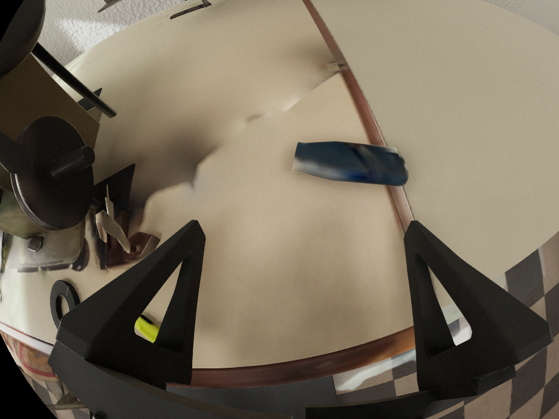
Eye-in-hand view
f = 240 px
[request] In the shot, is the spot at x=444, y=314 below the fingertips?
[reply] yes
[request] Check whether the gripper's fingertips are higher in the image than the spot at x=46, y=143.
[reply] no
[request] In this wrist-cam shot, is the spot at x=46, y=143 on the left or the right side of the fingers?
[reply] left
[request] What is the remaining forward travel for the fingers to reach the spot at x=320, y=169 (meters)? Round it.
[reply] 0.05 m
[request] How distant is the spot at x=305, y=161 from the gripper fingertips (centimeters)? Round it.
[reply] 5 cm
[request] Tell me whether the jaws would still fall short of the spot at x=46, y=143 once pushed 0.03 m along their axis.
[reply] no
